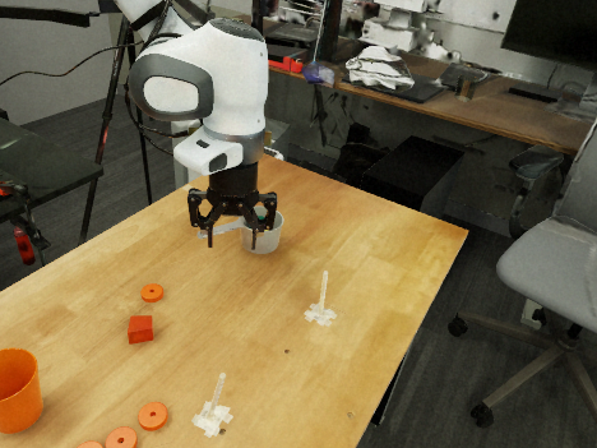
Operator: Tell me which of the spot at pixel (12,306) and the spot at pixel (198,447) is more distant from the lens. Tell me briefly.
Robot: The spot at pixel (12,306), I'd say.
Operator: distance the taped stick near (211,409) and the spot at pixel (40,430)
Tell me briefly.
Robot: About 0.212 m.
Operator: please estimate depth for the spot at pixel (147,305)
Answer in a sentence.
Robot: I'd estimate 0.743 m.
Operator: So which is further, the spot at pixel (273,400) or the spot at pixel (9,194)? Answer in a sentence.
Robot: The more distant is the spot at pixel (9,194).
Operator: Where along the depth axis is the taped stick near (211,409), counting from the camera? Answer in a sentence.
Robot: I'd say 0.576 m.
